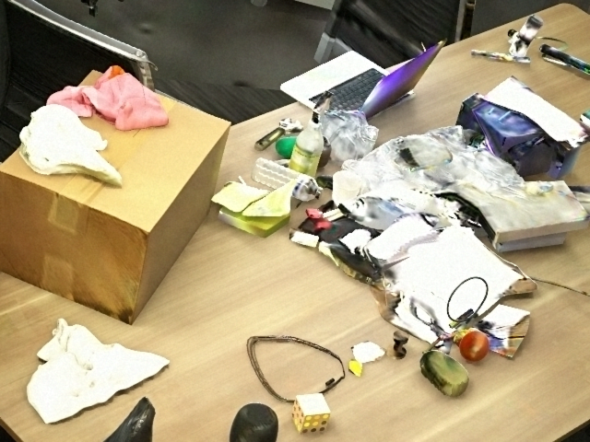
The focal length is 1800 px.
line length the flat white box at (511, 221) to the surface at (123, 204):
1.0 m.
the clear plastic bottle at (280, 178) range from camera:
4.3 m.
Euclidean the white towel at (64, 380)–the pink cloth at (125, 94):
0.7 m.
the flat white box at (511, 221) vs the white towel at (64, 380) nearer:
The white towel.
